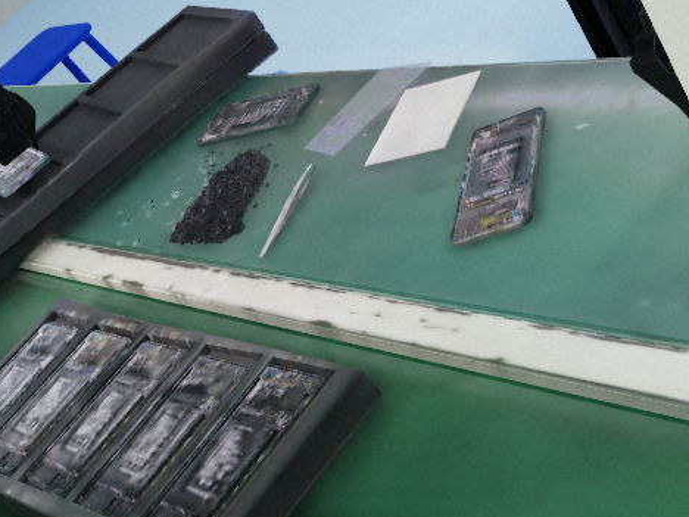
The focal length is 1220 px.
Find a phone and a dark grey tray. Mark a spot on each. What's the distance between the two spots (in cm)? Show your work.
Phone: at (53, 473), depth ≈ 105.7 cm
Dark grey tray: at (159, 62), depth ≈ 162.3 cm
Offset across the image ≈ 42.3 cm
Depth offset = 162.3 − 105.7 = 56.6 cm
Distance = √(offset across the image² + depth offset²) = √(42.3² + 56.6²) = 70.7 cm
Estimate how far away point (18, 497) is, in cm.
105.8
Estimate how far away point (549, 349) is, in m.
0.863
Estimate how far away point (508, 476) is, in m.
0.812
